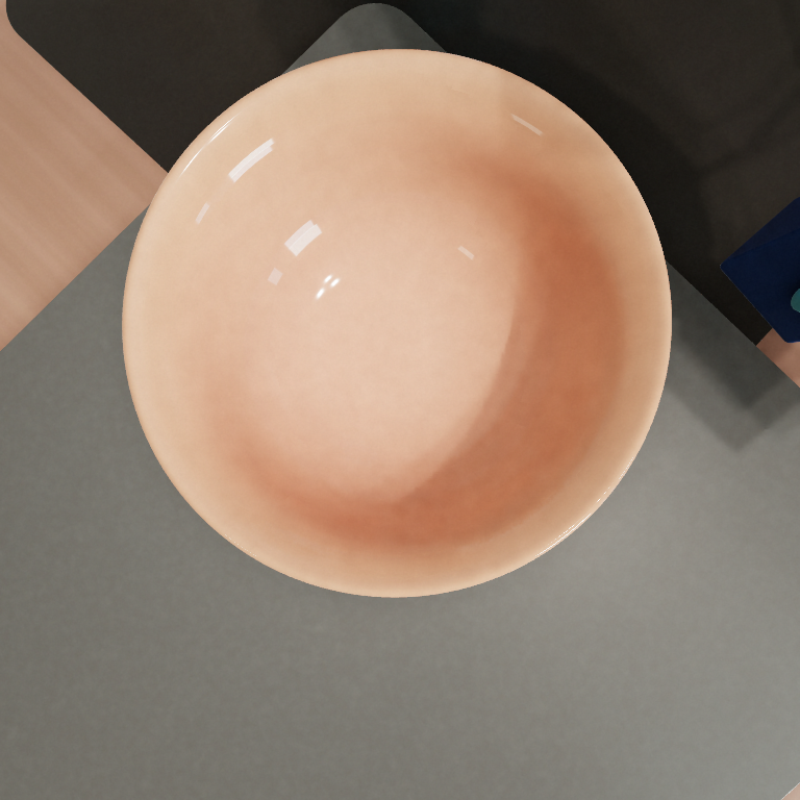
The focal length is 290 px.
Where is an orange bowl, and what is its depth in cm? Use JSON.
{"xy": [470, 321], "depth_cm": 8.9}
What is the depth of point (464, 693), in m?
0.097
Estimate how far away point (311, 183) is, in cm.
7.1
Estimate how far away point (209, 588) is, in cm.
10.1
